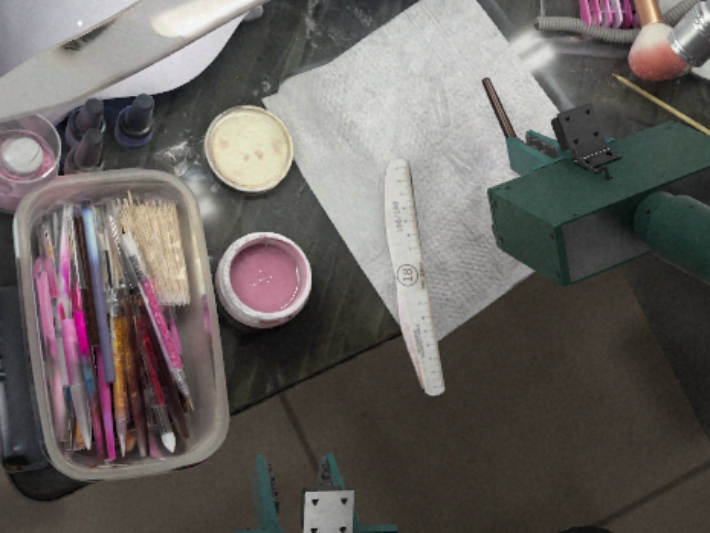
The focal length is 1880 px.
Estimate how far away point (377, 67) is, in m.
1.39
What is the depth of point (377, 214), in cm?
136.0
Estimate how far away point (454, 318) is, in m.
1.36
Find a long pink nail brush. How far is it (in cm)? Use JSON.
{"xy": [69, 352], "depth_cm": 123.5}
